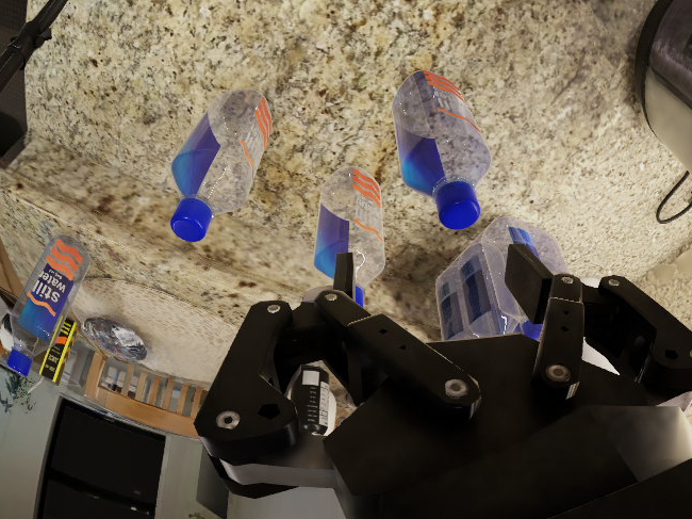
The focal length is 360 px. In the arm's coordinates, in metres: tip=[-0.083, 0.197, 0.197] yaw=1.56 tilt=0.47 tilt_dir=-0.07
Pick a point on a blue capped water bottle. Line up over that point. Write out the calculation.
Blue capped water bottle: at (242, 125)
Where the gripper would land: (394, 70)
Error right in the image: about -0.138 m
Error up in the image: about -0.011 m
Image right, in the arm's axes = (cos(yaw), sin(yaw)) = (cos(1.56), sin(1.56)) = (0.011, 1.000)
Image up, in the arm's axes = (-sin(yaw), cos(yaw)) = (-1.000, 0.011)
Move = error right * image right + error up * image up = -0.138 * (0.011, 1.000) + (-0.011) * (-1.000, 0.011) = (0.009, -0.138) m
Goal = tip + move = (-0.083, 0.197) + (0.009, -0.138) = (-0.074, 0.059) m
Distance to move = sqrt(0.009^2 + (-0.138)^2) = 0.138 m
Lined up already (within 0.02 m)? 0.138 >= 0.02, so no
